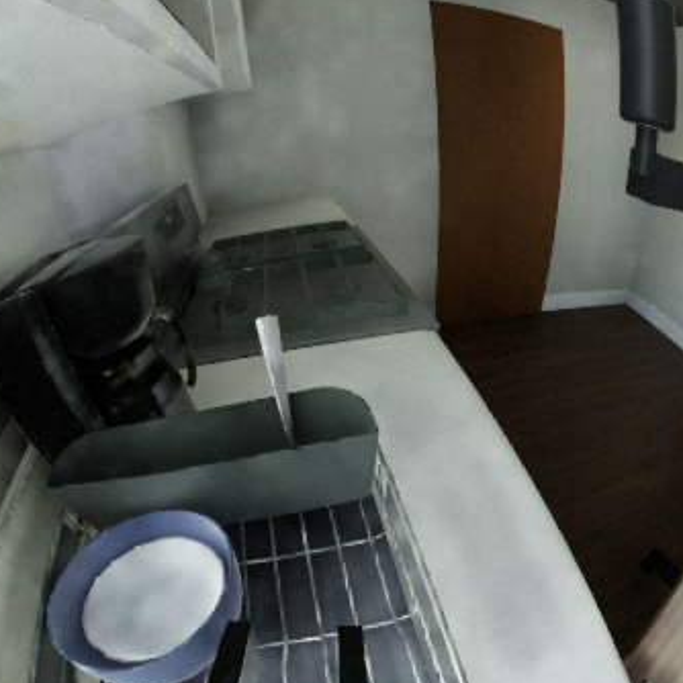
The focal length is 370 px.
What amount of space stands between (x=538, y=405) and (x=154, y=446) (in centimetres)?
188.2

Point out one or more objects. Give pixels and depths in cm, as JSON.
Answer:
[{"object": "dish rack cutlery holder", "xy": [340, 452], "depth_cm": 29.1}, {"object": "black coffee maker", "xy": [113, 285], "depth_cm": 29.4}, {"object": "blue bowl", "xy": [88, 565], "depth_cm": 23.6}]

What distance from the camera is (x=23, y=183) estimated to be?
1.295 ft

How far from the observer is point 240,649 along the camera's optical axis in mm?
68

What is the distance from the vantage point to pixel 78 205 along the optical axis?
0.572 m

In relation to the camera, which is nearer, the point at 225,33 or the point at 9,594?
the point at 9,594

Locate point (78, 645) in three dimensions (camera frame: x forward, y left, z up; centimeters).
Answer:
(16.4, 20.2, -22.5)

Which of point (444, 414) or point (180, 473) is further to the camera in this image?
point (444, 414)

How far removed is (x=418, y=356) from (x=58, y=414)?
53.7cm

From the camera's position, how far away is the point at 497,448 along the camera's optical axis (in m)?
0.448

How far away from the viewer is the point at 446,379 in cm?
57.6

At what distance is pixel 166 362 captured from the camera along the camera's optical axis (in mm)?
404

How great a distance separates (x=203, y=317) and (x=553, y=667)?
86.2 centimetres

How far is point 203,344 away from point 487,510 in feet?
1.880

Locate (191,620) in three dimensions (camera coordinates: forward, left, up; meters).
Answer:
(0.220, 0.120, -0.219)

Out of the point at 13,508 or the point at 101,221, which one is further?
the point at 101,221

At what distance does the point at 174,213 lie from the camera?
945 millimetres

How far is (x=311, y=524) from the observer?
0.355 metres
